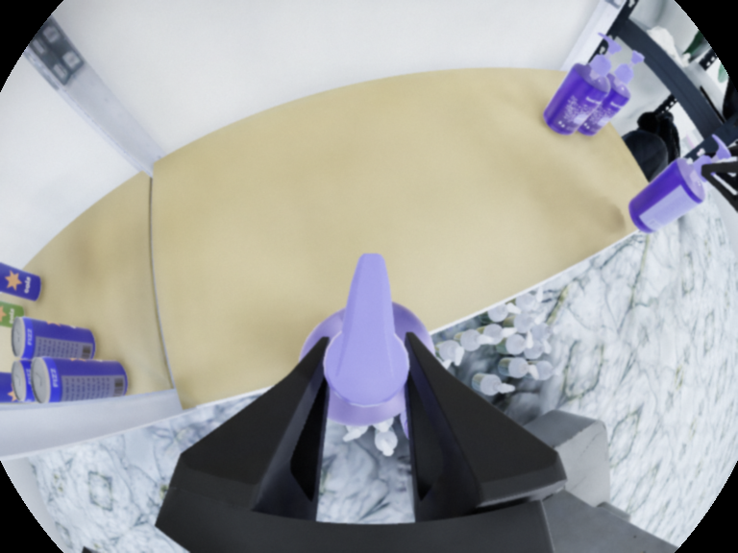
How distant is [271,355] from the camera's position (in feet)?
0.965

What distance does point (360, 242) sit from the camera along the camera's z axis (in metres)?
0.325

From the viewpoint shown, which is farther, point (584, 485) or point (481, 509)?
point (584, 485)

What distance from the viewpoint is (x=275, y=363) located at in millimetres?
292

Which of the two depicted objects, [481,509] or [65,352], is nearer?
[481,509]

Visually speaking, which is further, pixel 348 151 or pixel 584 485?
pixel 584 485

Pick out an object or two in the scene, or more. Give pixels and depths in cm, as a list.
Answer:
- purple pump bottle (582, 87): 26.6 cm

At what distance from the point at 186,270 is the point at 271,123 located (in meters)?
0.246

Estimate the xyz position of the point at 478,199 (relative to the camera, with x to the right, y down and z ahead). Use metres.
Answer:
(0.141, -0.100, 0.340)

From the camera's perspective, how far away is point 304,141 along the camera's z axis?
360 millimetres

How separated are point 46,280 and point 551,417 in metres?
1.253

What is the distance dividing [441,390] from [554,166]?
450mm

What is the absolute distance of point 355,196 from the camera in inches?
13.35

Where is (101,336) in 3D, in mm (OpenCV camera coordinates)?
(-412, 92, 293)

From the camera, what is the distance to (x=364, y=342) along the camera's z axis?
69 millimetres

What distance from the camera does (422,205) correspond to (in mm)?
337

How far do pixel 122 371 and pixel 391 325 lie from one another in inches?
16.35

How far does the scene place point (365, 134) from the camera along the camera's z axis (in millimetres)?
362
